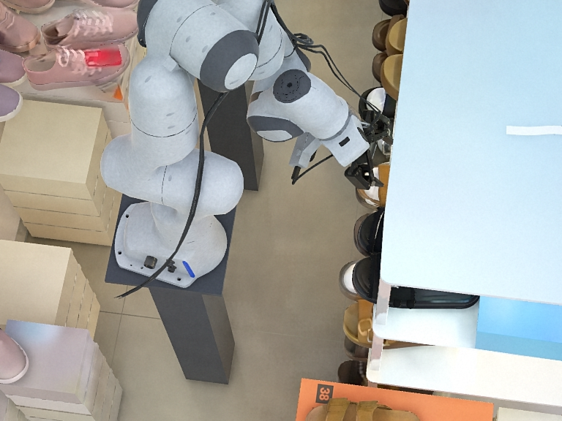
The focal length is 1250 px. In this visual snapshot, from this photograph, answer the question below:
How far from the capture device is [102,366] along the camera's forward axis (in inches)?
118.22

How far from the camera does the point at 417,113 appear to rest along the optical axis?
7.357ft

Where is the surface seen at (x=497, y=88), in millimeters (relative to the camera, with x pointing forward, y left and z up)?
(2256, -391, 220)

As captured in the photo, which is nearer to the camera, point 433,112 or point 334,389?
point 433,112

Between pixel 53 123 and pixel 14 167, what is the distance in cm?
14.8

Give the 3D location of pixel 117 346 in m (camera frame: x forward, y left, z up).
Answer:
(3.345, 0.438, -0.364)

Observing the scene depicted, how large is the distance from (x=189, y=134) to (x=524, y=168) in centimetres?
60.1

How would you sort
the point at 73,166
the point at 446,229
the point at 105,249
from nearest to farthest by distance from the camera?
the point at 446,229
the point at 73,166
the point at 105,249

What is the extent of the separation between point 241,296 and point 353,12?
0.948 metres

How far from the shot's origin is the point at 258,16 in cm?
198.1

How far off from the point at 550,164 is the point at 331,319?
1.263 meters

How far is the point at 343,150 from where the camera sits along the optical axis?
227.7 centimetres

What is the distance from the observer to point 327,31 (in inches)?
145.69

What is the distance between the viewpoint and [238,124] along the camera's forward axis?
122.91 inches

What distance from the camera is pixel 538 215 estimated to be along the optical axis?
2157 millimetres

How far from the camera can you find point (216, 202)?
2143mm

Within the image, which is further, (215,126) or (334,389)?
(215,126)

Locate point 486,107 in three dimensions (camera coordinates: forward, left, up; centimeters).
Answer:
(224.3, -37.0, 18.6)

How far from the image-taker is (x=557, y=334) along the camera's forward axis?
90.52 inches

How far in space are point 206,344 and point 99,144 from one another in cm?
60.1

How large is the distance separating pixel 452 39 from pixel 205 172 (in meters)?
0.537

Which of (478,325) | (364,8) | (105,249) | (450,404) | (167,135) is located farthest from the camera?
(364,8)
